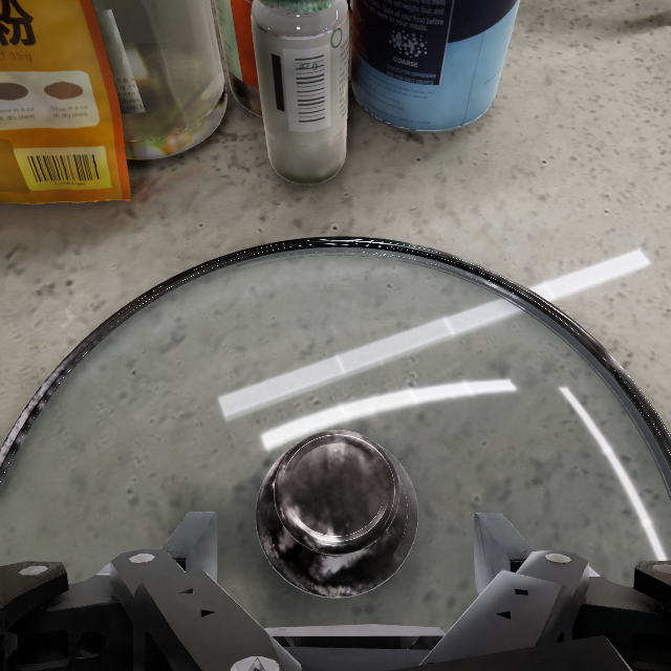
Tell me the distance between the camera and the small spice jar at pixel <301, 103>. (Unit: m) Approx. 0.263 m
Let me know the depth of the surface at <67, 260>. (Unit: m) Approx. 0.287 m
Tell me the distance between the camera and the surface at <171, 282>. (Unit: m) Approx. 0.276 m
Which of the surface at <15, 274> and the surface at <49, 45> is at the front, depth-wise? The surface at <49, 45>
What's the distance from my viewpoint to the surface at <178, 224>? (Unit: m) Approx. 0.298 m
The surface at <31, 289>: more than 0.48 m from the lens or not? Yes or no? No
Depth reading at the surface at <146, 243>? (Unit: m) Approx. 0.292 m
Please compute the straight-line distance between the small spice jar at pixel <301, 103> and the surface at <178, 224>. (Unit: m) Approx. 0.086 m
